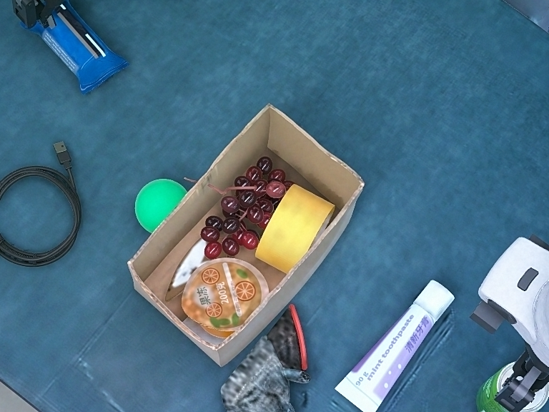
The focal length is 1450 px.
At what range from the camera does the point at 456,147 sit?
1675mm

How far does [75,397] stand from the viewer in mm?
1602

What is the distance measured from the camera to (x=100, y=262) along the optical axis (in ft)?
5.375

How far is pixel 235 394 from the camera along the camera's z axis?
1.583m

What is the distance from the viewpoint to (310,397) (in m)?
1.604

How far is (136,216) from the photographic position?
63.53 inches

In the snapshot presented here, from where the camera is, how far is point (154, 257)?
5.146 ft

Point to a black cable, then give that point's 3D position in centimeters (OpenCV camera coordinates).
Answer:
[71, 194], at (-23.1, -1.3, 164.5)

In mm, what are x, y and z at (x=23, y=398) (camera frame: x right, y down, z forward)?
(-277, 212, 1602)

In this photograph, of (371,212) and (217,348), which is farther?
(371,212)

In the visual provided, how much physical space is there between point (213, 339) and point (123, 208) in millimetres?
188

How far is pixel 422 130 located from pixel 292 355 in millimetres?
305

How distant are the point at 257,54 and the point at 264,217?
21.2 cm

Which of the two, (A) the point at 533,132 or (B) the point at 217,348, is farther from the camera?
(A) the point at 533,132

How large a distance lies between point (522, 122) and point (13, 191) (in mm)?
592

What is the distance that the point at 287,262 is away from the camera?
1565 millimetres

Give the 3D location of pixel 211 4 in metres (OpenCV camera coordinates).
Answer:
(-0.075, -0.238, 1.714)
